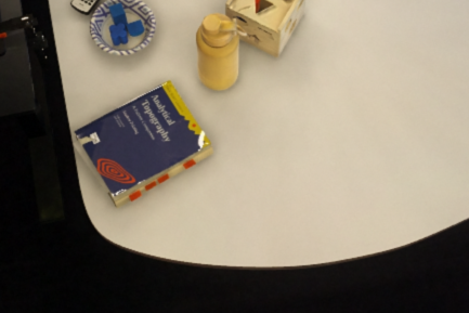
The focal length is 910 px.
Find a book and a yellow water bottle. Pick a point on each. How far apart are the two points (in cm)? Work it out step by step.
Book: pixel (128, 146), depth ≈ 195.7 cm
Yellow water bottle: pixel (225, 61), depth ≈ 193.9 cm
Difference in the image plane ≈ 28.0 cm
Depth difference = 195.7 - 193.9 = 1.8 cm
Straight-line distance = sqrt(difference in the image plane^2 + depth difference^2) = sqrt(28.0^2 + 1.8^2) = 28.1 cm
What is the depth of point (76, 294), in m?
2.61
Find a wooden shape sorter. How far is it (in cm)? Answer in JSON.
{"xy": [272, 17], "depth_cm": 201.9}
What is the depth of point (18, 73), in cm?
190.6
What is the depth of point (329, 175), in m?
2.02
